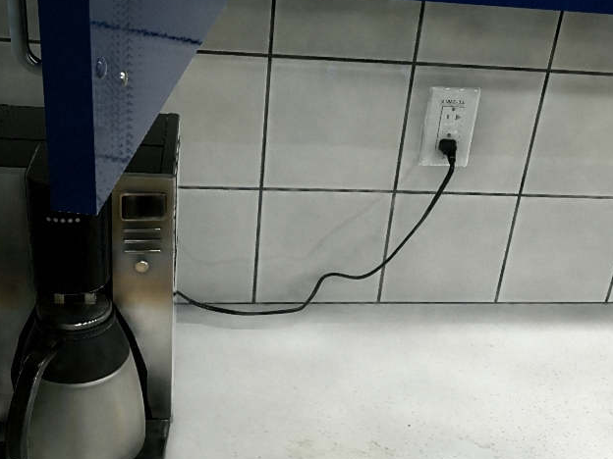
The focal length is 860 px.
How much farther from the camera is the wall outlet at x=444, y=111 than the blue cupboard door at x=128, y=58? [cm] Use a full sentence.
The difference in camera distance, the wall outlet at x=444, y=111 minus the blue cupboard door at x=128, y=58, is 80.6cm.
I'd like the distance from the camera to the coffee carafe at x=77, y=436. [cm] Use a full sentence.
The coffee carafe at x=77, y=436 lies at roughly 95.8cm from the camera.
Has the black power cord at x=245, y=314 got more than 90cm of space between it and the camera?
Yes
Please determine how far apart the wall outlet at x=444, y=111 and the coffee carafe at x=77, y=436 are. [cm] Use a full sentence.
Measured in 3D, the distance from the wall outlet at x=444, y=111 to the coffee carafe at x=77, y=436 is 66.2cm.
